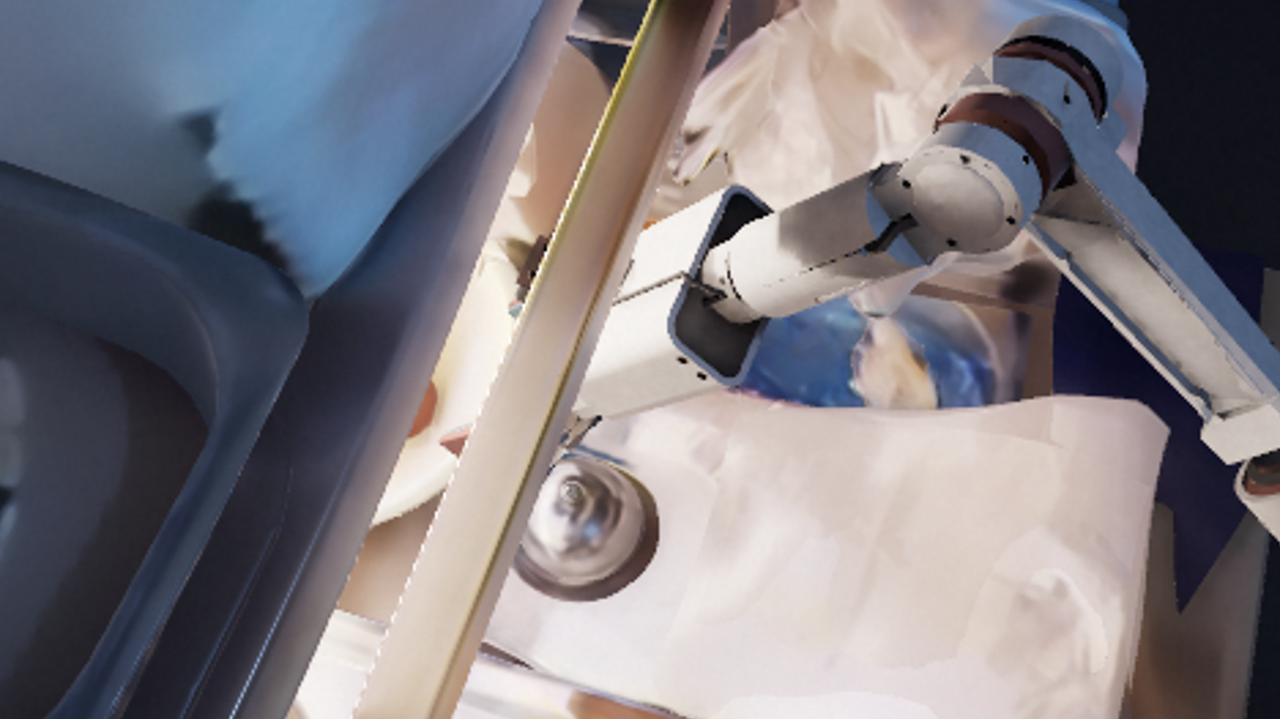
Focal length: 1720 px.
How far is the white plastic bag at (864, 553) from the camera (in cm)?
83.4
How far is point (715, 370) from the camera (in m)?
0.695
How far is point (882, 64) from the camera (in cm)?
85.9
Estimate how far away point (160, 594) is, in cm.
31.0
